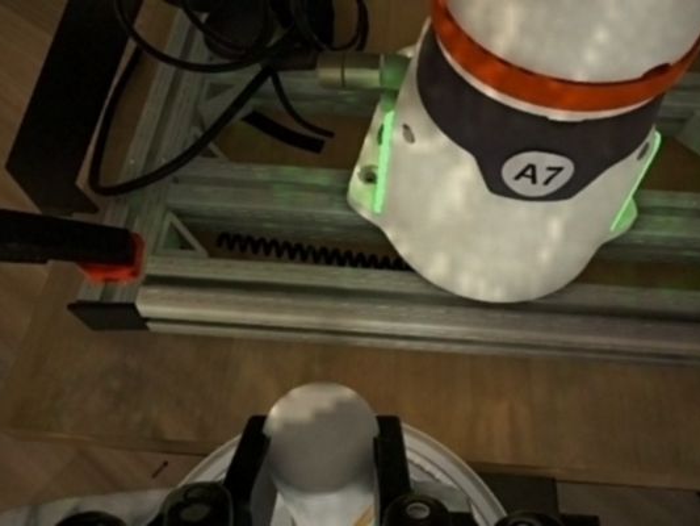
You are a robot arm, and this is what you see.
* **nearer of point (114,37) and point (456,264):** point (456,264)
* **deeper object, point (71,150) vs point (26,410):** point (71,150)
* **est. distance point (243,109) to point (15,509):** 31.2 cm
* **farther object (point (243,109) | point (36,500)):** point (36,500)
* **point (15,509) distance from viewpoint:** 29.9 cm
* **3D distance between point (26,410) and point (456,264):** 27.0 cm
